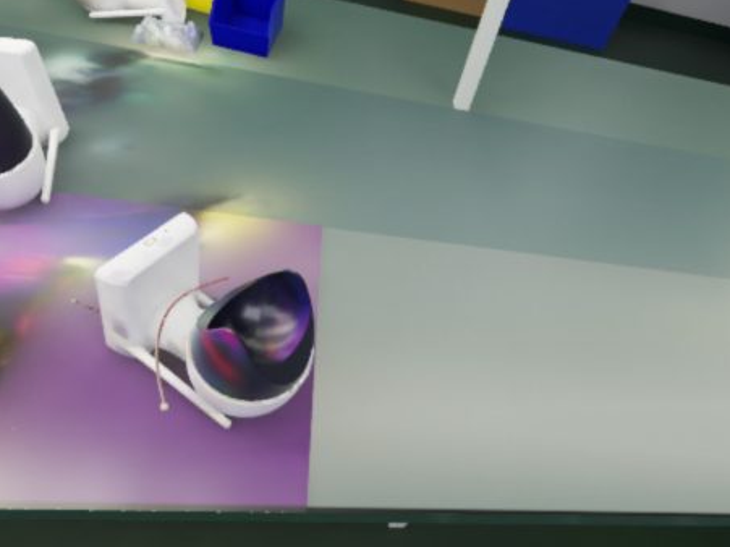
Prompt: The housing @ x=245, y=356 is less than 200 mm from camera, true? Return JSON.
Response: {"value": false}

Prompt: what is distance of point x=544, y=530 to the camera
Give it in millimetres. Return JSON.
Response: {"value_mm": 1189}

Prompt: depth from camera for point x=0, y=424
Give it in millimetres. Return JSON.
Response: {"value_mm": 449}

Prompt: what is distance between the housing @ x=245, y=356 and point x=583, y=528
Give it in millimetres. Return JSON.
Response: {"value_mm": 1219}

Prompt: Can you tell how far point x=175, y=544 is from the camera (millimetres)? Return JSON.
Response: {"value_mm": 1039}

